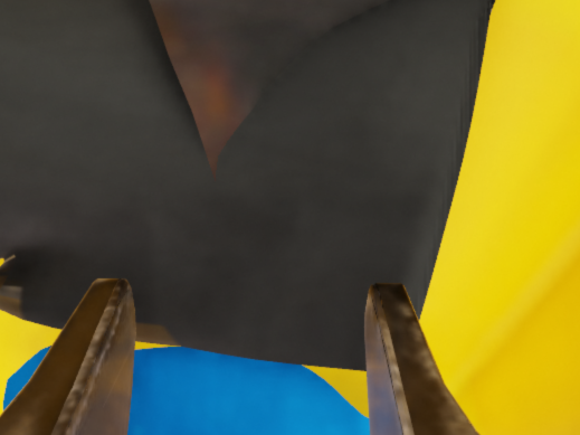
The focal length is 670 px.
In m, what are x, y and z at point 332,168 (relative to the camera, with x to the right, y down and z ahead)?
(0.008, -0.010, 0.131)

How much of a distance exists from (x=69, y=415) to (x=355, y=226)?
0.076 meters

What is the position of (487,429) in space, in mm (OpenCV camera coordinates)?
(66, 71, 223)

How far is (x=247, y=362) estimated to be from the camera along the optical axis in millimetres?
203

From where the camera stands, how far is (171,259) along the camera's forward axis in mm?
160

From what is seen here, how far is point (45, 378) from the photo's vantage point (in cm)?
8.8

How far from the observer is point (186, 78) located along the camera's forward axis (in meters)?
0.110

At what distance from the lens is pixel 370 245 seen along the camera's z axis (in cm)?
14.7

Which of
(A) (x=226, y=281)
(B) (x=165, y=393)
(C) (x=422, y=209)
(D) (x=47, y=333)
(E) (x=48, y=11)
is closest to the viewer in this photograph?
(E) (x=48, y=11)

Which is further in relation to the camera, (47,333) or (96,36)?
(47,333)

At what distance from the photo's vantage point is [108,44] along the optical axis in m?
0.115

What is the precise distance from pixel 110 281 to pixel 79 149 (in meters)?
0.036

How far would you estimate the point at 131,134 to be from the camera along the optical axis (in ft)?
0.415

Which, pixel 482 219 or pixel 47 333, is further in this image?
pixel 47 333

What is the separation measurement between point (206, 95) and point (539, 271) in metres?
0.118

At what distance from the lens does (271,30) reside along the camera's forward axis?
0.106 metres

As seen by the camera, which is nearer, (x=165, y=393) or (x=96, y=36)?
(x=96, y=36)

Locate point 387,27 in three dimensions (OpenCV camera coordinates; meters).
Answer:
(0.016, -0.032, 0.112)

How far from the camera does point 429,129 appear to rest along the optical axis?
0.122 m

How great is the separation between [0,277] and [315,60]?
112 millimetres

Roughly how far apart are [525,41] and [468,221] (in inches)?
2.20

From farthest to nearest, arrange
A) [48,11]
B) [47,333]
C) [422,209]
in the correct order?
[47,333] → [422,209] → [48,11]
